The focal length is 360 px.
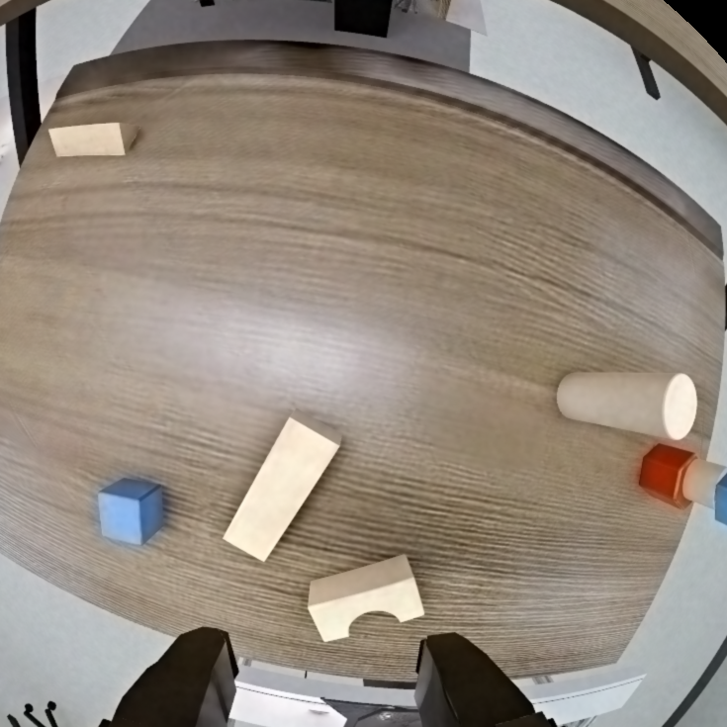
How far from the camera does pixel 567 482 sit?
0.679 ft

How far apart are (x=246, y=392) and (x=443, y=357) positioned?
0.110 meters

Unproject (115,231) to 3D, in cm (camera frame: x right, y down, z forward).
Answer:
(-15.4, -9.0, 18.5)

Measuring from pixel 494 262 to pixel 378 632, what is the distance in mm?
246

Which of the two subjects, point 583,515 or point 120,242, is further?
point 583,515

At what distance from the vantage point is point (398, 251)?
0.654ft

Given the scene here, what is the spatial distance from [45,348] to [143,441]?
0.102 meters

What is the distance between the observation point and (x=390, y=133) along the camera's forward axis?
0.201 meters

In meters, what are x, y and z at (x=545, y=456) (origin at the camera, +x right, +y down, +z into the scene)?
(0.116, 0.055, 0.206)

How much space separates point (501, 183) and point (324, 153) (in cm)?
11.1

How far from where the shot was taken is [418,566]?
198mm

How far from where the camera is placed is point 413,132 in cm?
20.2

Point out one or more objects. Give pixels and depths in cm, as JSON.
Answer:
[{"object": "natural wood arch block", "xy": [390, 575], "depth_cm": 17.7}, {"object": "short natural wood cylinder", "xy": [699, 482], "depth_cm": 15.8}, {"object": "natural wood triangular prism", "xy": [82, 138], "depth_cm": 17.0}, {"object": "red hexagonal block", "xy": [671, 466], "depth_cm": 18.2}, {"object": "tall natural wood cylinder", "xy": [664, 413], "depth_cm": 11.8}]

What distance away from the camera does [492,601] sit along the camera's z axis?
0.663 feet

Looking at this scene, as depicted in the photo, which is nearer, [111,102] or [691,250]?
[111,102]

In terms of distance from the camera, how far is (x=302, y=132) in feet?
0.643

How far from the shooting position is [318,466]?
7.00 inches
